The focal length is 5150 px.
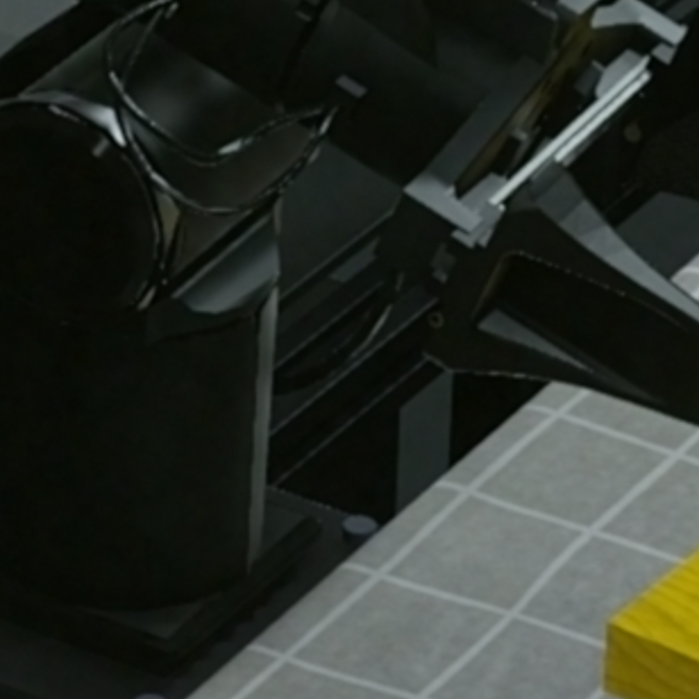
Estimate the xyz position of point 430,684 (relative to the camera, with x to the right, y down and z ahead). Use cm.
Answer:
(2.1, 8.7, 133.8)

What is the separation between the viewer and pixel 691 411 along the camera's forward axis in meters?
1.215

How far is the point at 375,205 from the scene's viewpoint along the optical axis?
1644 mm

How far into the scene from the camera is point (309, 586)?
4.549 ft

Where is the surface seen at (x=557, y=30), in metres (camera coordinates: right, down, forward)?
(0.050, -0.077, 1.245)

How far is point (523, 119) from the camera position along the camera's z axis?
4.090 ft

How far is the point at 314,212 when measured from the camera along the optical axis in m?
1.639

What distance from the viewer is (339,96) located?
1.248 meters

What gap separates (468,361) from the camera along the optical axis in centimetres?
121.7

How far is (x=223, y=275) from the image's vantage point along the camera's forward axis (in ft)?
4.336

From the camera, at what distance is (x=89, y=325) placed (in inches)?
51.08

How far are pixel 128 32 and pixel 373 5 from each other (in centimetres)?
9.1

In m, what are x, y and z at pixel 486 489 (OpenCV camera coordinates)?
(0.038, 0.039, 1.421)
